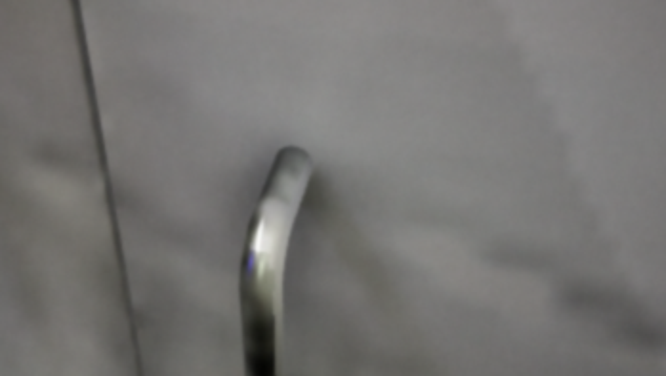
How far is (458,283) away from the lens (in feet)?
0.576

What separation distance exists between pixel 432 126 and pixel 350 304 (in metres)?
0.050

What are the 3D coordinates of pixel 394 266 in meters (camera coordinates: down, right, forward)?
(0.016, 0.012, 0.176)

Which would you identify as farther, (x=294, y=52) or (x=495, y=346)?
(x=495, y=346)

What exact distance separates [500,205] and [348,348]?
0.054 meters

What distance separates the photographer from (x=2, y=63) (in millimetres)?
167

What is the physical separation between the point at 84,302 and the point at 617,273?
0.122 meters

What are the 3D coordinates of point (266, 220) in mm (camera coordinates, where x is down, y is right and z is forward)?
(6, -11, 147)

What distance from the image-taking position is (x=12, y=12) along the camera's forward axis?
6.27 inches

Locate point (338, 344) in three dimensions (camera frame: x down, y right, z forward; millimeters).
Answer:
(35, 1, 194)

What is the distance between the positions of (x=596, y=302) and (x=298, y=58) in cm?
7.7

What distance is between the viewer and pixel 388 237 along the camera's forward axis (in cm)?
17.2

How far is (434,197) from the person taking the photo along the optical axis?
16.4cm

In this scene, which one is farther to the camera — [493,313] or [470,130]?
[493,313]

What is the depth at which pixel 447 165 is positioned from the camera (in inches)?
6.23

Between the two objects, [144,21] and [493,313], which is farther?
[493,313]

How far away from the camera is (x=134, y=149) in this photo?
6.73 inches

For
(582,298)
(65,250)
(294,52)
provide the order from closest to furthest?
(294,52)
(582,298)
(65,250)

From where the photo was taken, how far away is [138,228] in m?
0.184

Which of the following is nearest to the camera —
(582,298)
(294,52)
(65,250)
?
(294,52)

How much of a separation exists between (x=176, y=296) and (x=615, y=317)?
0.094 meters

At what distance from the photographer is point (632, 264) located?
164 millimetres

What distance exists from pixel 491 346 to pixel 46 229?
10.2 centimetres
